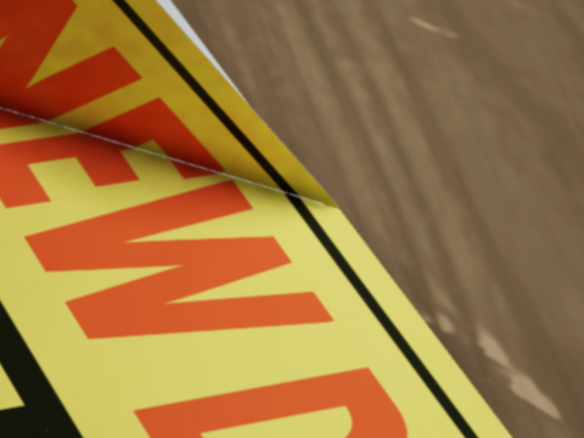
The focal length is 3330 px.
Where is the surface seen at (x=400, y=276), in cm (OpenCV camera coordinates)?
(1.7, 0.9, 51.7)

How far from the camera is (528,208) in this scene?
1.761 feet

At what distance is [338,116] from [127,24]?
0.05 meters

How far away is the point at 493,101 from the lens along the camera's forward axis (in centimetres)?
56.2

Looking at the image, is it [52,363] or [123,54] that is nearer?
[52,363]

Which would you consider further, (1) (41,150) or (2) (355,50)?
(2) (355,50)

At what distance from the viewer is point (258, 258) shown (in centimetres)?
51.0

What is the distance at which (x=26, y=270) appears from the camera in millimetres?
500

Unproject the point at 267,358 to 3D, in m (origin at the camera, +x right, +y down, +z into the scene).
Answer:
(-0.004, 0.020, 0.489)

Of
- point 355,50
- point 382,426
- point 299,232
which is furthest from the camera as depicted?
point 355,50

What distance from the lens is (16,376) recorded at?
18.86 inches

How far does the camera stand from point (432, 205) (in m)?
0.54

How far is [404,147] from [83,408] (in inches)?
3.75

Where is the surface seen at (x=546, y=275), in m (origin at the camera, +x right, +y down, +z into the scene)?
(0.040, 0.009, 0.522)

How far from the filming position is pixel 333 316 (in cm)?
49.9

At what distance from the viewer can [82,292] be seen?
0.50m

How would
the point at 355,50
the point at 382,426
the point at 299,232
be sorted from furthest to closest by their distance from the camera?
the point at 355,50, the point at 299,232, the point at 382,426

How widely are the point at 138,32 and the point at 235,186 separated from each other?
30 mm

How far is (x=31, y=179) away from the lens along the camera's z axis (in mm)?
520

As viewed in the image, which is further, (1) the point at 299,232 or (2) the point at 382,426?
(1) the point at 299,232

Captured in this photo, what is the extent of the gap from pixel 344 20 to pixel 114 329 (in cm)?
10.7

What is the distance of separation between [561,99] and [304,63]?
0.144ft
